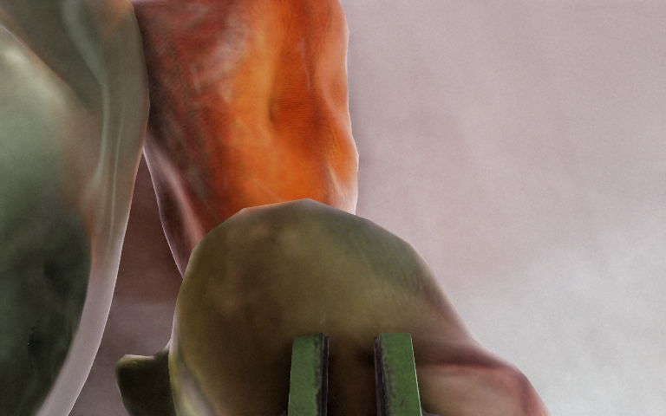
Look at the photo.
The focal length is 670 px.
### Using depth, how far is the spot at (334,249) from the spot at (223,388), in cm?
4.4

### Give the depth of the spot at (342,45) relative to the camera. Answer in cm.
36.3

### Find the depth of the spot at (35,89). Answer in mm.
188

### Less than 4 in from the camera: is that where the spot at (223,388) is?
No.

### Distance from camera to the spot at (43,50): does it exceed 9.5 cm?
Yes.

